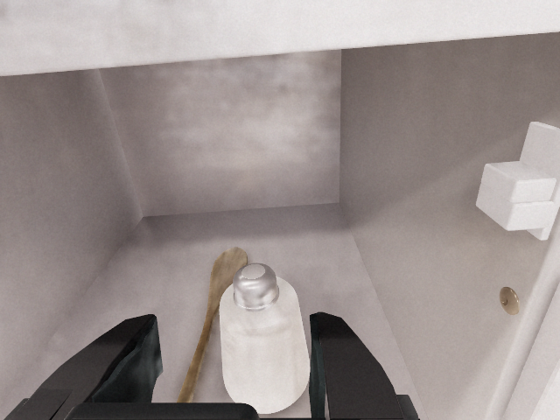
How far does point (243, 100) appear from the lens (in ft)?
1.067

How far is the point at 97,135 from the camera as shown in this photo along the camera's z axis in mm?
300

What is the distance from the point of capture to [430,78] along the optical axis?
135 millimetres

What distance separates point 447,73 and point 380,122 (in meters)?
0.084

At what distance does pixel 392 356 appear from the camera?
195 mm

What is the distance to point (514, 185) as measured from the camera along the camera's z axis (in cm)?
7.5

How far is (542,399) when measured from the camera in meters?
0.092

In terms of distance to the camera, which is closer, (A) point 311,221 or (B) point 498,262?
(B) point 498,262

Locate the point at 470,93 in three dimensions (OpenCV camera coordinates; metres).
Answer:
(0.064, -0.039, 0.108)

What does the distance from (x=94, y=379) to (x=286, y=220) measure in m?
0.276

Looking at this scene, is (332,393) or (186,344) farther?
(186,344)

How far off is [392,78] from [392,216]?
0.079 m

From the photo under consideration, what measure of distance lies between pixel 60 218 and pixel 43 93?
9.1 cm

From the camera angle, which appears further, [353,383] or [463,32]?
[353,383]

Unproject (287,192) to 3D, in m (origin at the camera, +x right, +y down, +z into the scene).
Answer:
(0.009, -0.021, 0.373)

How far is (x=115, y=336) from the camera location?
0.099 metres

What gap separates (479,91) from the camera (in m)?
0.103

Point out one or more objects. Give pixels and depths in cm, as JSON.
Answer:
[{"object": "wooden spoon", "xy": [238, 257], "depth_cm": 28.9}, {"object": "white container", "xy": [264, 315], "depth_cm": 15.1}]
